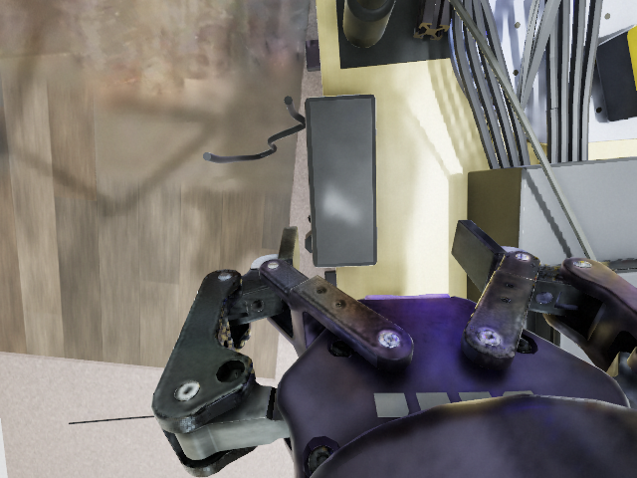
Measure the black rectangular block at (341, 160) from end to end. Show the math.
Actual size ~ 15.7 cm
Opposite edges: (340, 95), (344, 266)
Apparent size = sqrt((344 - 340)**2 + (266 - 95)**2) = 171 px
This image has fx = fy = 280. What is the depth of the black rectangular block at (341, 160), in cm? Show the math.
Distance from the camera = focal length * actual size / apparent size = 280 * 15.7 / 171 = 25.7 cm
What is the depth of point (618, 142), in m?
0.287
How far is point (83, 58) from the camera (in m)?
0.946
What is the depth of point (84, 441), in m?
1.225
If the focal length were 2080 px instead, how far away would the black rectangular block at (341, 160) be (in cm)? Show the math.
Distance from the camera = focal length * actual size / apparent size = 2080 * 15.7 / 171 = 191.0 cm
